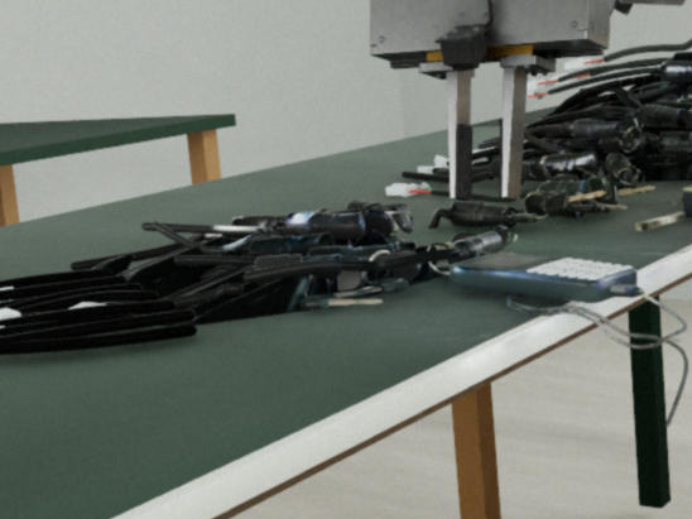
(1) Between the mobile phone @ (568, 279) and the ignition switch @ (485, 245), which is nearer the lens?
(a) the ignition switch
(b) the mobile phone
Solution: b
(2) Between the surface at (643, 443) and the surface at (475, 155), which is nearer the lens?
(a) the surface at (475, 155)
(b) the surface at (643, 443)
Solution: a
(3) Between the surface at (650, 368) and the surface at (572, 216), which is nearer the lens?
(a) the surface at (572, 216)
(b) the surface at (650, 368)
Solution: a
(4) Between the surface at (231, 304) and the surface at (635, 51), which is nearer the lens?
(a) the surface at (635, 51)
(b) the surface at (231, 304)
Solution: b
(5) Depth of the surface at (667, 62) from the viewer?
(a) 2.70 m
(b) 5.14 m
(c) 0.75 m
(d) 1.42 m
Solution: d
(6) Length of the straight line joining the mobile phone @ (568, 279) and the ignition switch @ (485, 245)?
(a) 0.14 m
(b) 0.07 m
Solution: a
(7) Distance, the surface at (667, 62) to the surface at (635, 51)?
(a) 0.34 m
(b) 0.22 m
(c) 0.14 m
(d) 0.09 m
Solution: c
